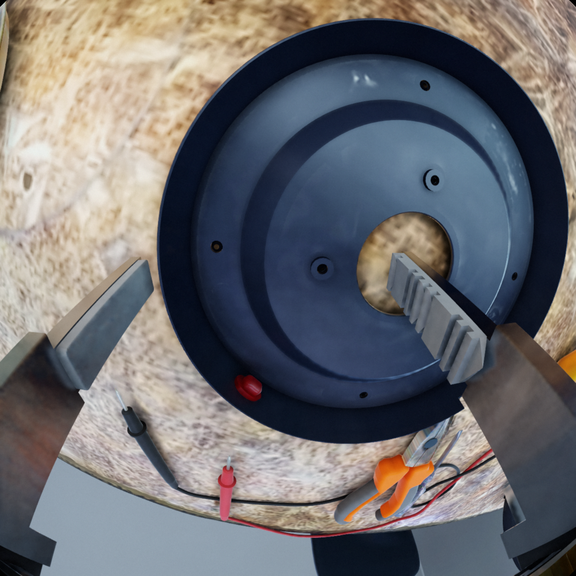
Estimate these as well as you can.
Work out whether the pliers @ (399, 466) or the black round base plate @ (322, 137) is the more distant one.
pliers
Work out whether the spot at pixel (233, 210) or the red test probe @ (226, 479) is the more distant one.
red test probe @ (226, 479)
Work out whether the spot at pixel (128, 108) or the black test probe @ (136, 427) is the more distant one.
black test probe @ (136, 427)
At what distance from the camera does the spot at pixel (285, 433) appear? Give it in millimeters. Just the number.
100
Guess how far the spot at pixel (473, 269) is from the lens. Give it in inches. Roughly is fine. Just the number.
3
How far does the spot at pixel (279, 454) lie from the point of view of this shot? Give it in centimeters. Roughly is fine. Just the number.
14
